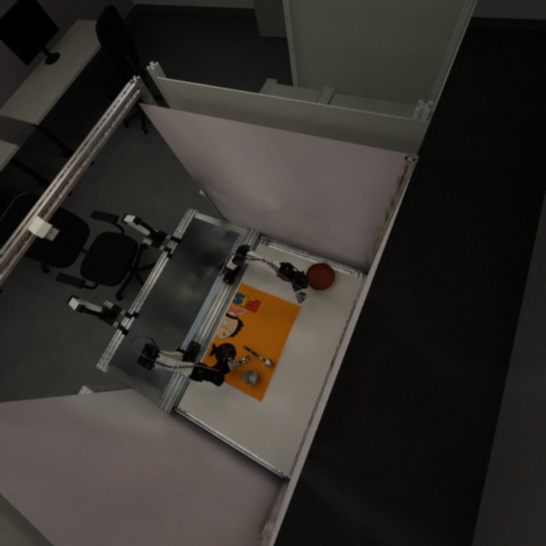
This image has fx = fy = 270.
Q: Not the pixel distance, the real one: how far is the spot at (271,195) from the spot at (470,461)?
(a) 1.40 m
(b) 2.18 m
A: (b)
Q: How far is the orange cloth at (274,322) located from the orange-red plate at (317,281)?
(a) 2.69 m
(b) 0.71 m
(c) 1.38 m
(d) 0.36 m
A: (d)
Q: what depth is the orange cloth at (274,322) at
(a) 0.91 m
(b) 1.61 m
A: (b)
Q: How far is the orange-red plate at (317,281) from where the picture was taken?
(a) 1.64 m
(b) 3.08 m
(c) 5.77 m
A: (a)
Q: Depth reading at the spot at (187,435)?
(a) 0.67 m
(b) 2.95 m
(c) 0.32 m
(d) 1.40 m
A: (d)
Q: Who's closer to the camera, the spot at (338,323) or the spot at (470,461)?
(a) the spot at (338,323)
(b) the spot at (470,461)
A: (a)
Q: Of the spot at (337,394) and the spot at (138,444), which sits deeper in the scene?
(a) the spot at (337,394)
(b) the spot at (138,444)
A: (a)
Q: Where along the depth axis is the spot at (368,535), counting from the camera?
(a) 3.74 m
(b) 1.79 m
A: (b)
